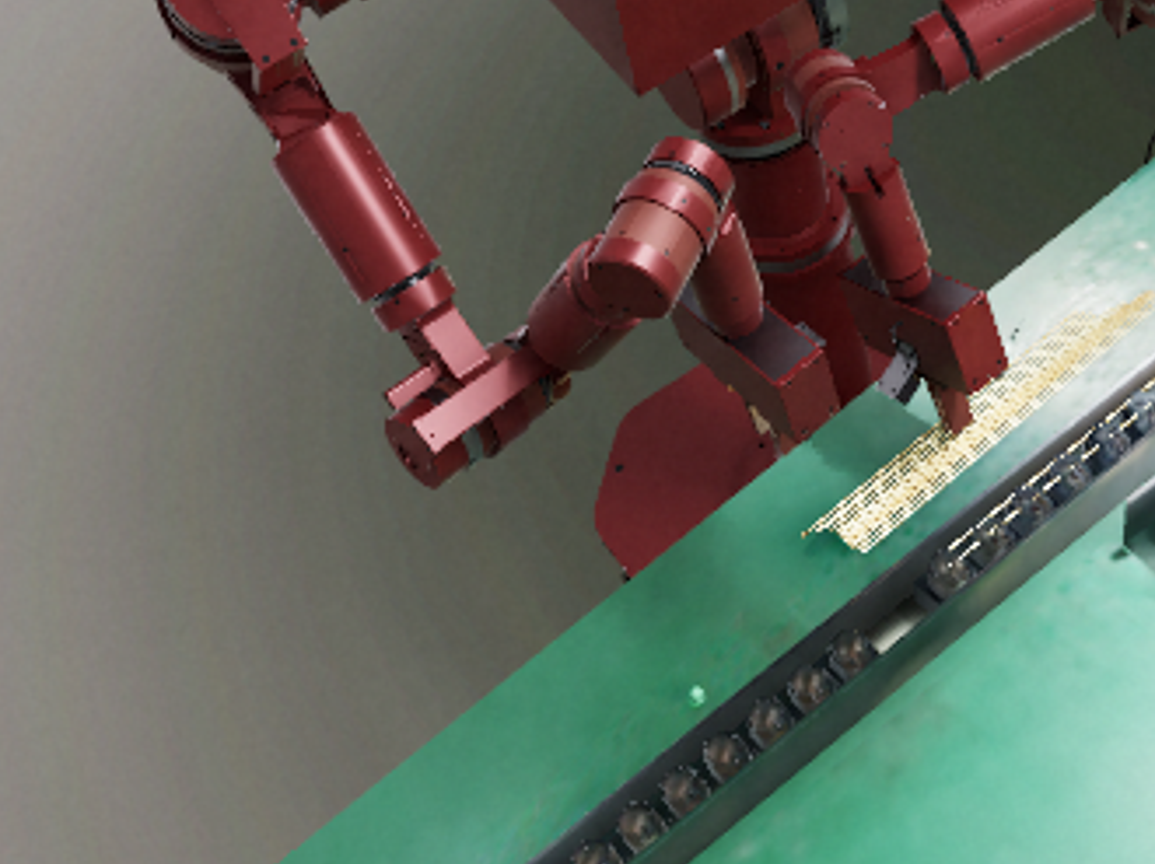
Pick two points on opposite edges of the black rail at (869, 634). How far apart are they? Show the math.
Physical size ≈ 7.9 cm
Edges: (846, 605), (908, 682)
Apparent size = √((908 - 846)² + (682 - 605)²) = 99 px
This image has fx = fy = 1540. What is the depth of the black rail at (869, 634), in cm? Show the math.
Depth = focal length × physical size / apparent size = 1540 × 7.9 / 99 = 122.9 cm
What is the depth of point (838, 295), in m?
1.57
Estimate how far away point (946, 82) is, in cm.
112.9
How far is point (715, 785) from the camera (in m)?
1.18
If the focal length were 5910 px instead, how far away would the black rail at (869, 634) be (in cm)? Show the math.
Depth = focal length × physical size / apparent size = 5910 × 7.9 / 99 = 471.6 cm
